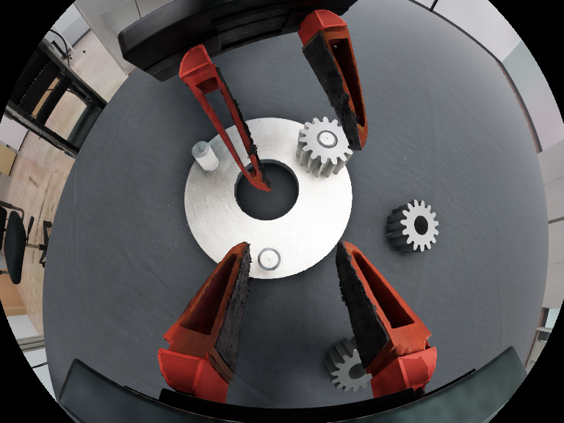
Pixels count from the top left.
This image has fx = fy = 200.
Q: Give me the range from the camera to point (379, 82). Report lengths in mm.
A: ~198 mm
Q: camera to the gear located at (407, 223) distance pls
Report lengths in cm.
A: ~13.5 cm
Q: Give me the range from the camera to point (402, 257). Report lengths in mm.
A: ~154 mm
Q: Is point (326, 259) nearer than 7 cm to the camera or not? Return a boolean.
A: false
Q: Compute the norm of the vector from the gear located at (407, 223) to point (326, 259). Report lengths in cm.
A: ~7.0 cm
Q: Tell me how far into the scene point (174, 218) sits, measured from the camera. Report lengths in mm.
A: ~158 mm
